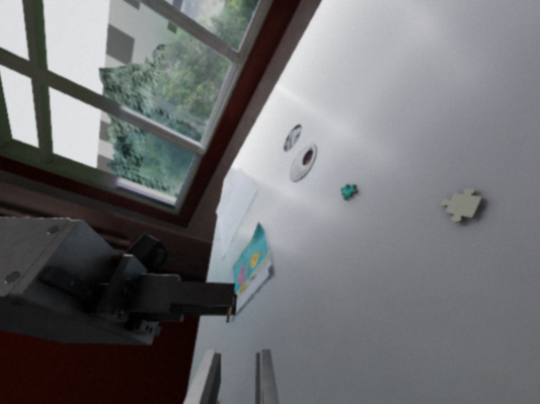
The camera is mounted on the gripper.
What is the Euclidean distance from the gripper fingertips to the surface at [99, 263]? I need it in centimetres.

Distance from the claw tips to the surface at [99, 263] is estimated at 10.8 centimetres.

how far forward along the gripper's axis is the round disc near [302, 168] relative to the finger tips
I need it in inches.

In the pointing direction, the distance still to close between the jaws and the round disc near [302, 168] is 8.4 inches.

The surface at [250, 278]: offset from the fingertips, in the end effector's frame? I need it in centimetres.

The TCP reaches the surface at [250, 278] after a tool-frame translation of 0.3 centimetres to the left, 4.7 centimetres down and 23.6 centimetres forward.

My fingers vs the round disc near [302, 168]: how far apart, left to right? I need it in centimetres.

The arm's lateral step to align the jaws with the round disc near [302, 168] is 7.9 centimetres to the right.

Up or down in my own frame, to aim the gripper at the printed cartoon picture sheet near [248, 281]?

In the gripper's own frame, pointing straight at the printed cartoon picture sheet near [248, 281] requires the gripper to move down.

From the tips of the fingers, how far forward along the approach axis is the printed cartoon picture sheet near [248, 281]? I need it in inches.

Along where the gripper points, the separation between its tips and the printed cartoon picture sheet near [248, 281] is 9.4 inches.

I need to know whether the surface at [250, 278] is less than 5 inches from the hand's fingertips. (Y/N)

N

